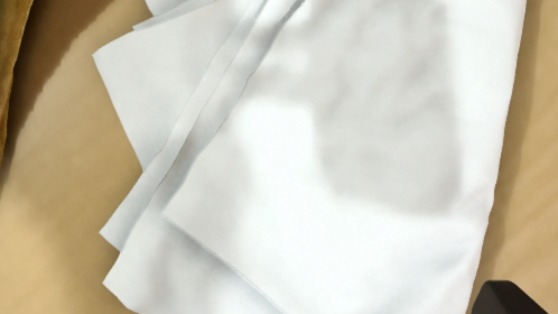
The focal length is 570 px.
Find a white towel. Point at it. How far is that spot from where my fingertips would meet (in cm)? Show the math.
Where the fingertips would meet: pixel (223, 298), depth ≈ 9.8 cm
White towel: pixel (323, 118), depth ≈ 21.0 cm
Forward = object depth - fingertip depth = 21.0 - 9.8 = 11.2 cm
Right of the fingertips ≈ 4.0 cm
Down from the fingertips ≈ -3.2 cm
Straight-line distance = √(forward² + right² + down²) = √(11.2² + 4.0² + (-3.2)²) = 12.3 cm
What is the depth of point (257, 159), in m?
0.216
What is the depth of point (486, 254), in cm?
21.5
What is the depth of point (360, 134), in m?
0.207
